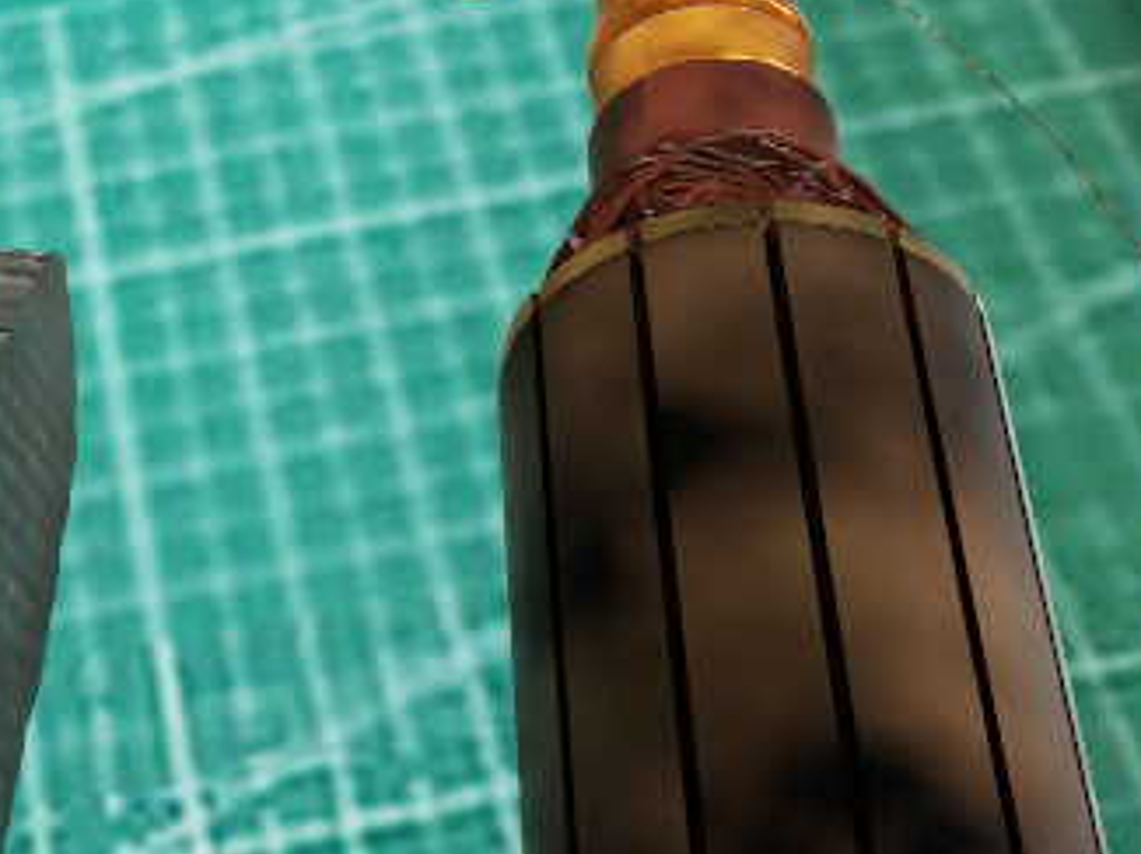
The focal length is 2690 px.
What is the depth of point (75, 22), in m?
0.231
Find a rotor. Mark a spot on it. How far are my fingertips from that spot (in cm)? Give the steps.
Where the fingertips would meet: at (611, 307), depth ≈ 13.8 cm
Rotor: at (810, 533), depth ≈ 15.0 cm
Forward = object depth - fingertip depth = 15.0 - 13.8 = 1.2 cm
Right of the fingertips ≈ 1.3 cm
Down from the fingertips ≈ 1.4 cm
Straight-line distance = √(forward² + right² + down²) = √(1.2² + 1.3² + 1.4²) = 2.3 cm
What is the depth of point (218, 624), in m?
0.186
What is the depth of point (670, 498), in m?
0.153
